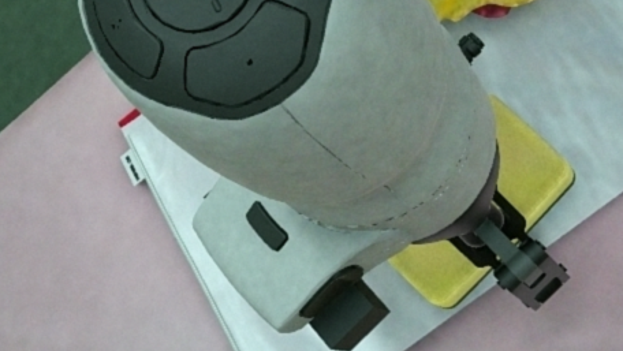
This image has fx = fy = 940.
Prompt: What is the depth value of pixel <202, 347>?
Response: around 60.4 cm

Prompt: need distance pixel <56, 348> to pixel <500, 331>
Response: around 30.1 cm

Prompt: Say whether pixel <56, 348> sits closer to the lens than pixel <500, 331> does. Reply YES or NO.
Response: NO

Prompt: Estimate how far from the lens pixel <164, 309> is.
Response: around 62.0 cm

